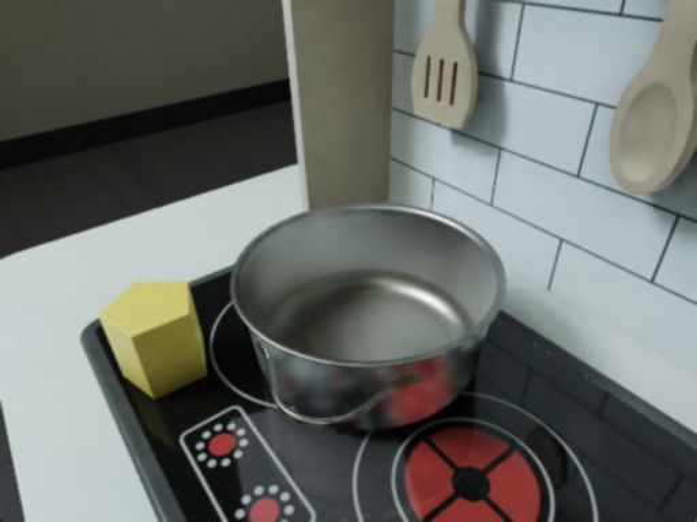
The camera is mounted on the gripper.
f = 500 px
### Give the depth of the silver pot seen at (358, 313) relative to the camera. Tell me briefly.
277 mm.

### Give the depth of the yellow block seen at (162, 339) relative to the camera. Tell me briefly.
219 mm.

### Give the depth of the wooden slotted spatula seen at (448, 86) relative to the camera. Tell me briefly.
271 mm.

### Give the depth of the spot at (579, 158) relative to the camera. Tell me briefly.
249 mm.

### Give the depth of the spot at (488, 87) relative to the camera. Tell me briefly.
278 mm.

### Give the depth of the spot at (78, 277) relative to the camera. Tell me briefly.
320 mm.

